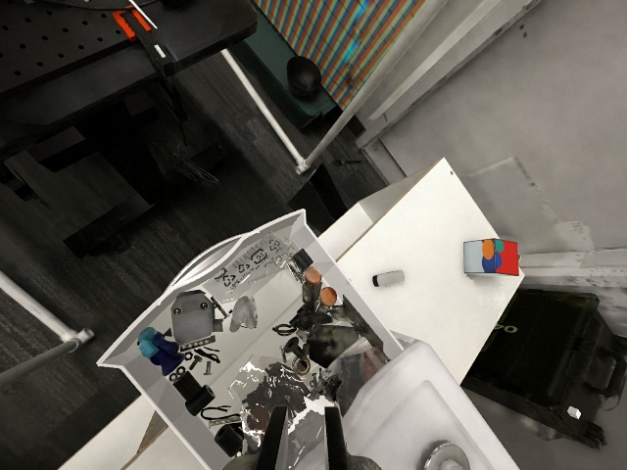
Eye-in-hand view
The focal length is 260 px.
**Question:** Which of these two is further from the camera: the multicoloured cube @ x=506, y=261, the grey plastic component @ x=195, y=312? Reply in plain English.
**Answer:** The multicoloured cube is further away.

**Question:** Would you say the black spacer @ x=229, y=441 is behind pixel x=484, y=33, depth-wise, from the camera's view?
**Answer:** no

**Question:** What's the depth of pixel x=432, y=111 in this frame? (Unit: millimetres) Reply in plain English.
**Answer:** Maybe 1117 mm.

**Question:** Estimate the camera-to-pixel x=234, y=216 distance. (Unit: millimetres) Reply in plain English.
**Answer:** It's roughly 1157 mm from the lens.

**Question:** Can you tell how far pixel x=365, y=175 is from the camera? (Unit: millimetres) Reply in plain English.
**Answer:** It's 1436 mm away.

